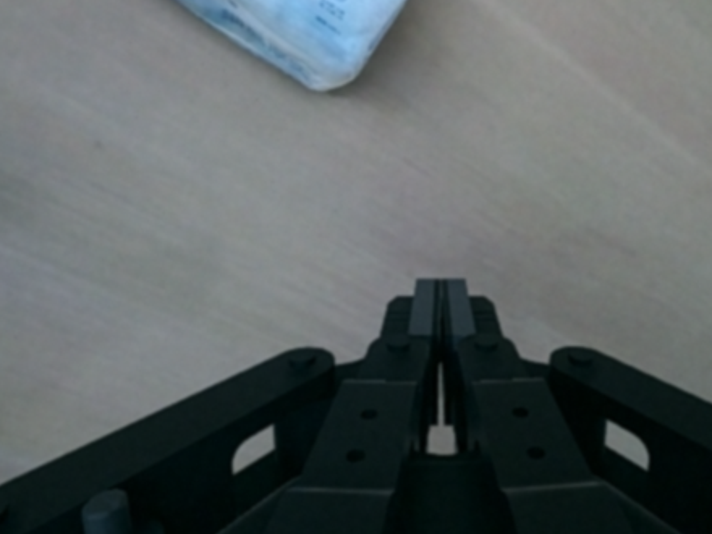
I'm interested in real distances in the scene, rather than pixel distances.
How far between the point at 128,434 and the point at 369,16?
0.229 metres

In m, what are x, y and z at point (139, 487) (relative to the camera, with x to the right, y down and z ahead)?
(-0.028, 0.029, 0.087)

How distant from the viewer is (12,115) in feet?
1.030

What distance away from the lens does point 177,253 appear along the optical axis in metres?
0.340

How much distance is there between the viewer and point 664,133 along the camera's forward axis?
1.287 feet

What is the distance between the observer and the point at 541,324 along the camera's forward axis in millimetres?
396

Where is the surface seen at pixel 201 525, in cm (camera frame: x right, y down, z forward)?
(-2.2, 3.9, 9.6)

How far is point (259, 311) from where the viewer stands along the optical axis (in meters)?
0.355

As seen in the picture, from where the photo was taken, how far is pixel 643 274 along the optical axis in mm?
408

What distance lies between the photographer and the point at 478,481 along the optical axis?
3.09 inches

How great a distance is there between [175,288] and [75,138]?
0.096 m

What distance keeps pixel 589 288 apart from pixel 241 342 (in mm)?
246

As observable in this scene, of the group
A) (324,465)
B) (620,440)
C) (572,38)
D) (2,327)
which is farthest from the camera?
(620,440)

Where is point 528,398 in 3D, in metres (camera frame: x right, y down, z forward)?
(0.027, 0.020, 0.085)

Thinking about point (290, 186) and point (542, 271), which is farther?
point (542, 271)

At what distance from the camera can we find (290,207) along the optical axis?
348mm

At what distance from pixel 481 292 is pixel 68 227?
24.6 cm

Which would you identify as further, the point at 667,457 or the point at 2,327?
the point at 2,327

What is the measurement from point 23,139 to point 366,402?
0.298m

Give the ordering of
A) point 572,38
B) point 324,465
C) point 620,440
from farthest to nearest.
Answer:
point 620,440 > point 572,38 > point 324,465

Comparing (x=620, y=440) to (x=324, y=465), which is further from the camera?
(x=620, y=440)

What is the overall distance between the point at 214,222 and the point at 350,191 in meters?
0.080

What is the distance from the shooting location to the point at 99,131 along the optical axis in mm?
322
